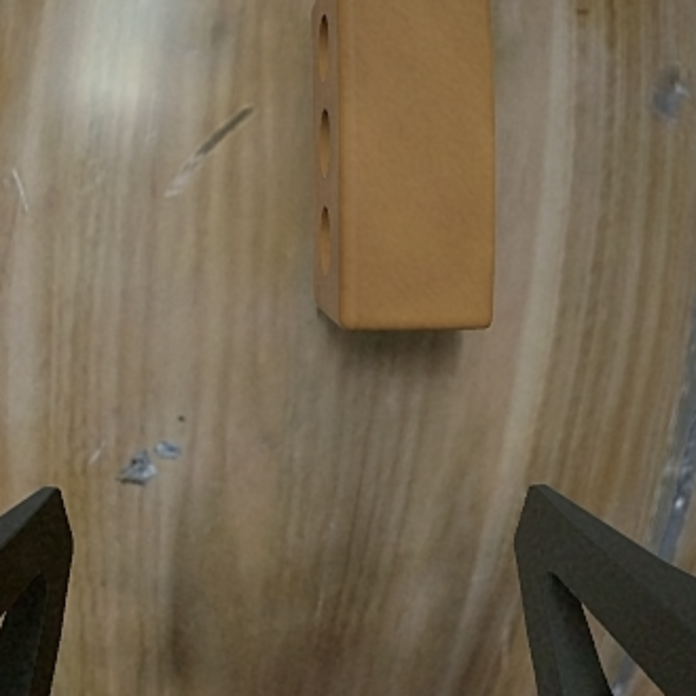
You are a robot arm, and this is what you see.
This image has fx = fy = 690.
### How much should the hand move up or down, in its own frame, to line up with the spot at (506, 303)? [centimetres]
down by 2.1

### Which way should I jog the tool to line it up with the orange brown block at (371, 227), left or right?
right

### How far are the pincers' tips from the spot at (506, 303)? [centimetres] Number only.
14.8

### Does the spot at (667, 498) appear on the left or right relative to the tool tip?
right

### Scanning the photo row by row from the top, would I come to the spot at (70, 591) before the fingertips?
no

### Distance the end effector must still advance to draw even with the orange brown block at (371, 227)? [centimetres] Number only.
7.6

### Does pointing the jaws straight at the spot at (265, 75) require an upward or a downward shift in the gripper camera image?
up

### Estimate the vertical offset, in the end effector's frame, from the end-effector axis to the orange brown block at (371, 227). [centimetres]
up by 2.3

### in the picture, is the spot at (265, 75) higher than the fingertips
yes

